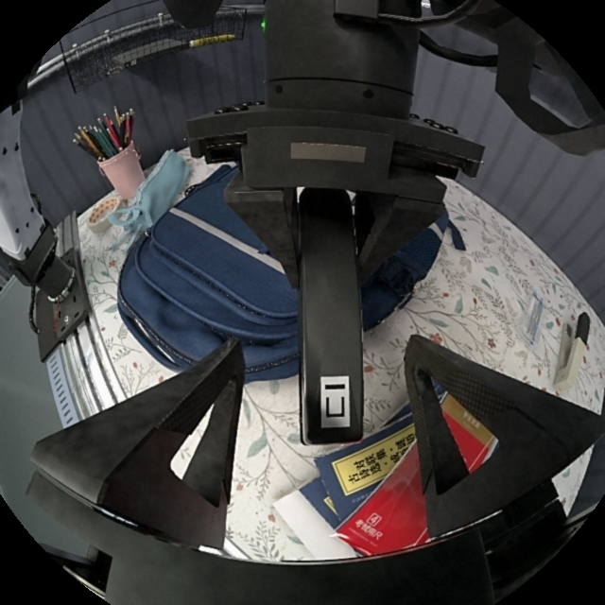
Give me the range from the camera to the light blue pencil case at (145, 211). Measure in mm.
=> 322 millimetres
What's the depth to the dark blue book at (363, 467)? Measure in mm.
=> 165 millimetres
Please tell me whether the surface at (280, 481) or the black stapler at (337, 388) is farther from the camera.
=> The surface at (280, 481)
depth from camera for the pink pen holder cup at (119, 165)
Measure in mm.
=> 334 millimetres
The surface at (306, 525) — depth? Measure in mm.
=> 155 millimetres
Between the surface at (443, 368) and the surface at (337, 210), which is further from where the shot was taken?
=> The surface at (337, 210)
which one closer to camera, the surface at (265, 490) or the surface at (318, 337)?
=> The surface at (318, 337)
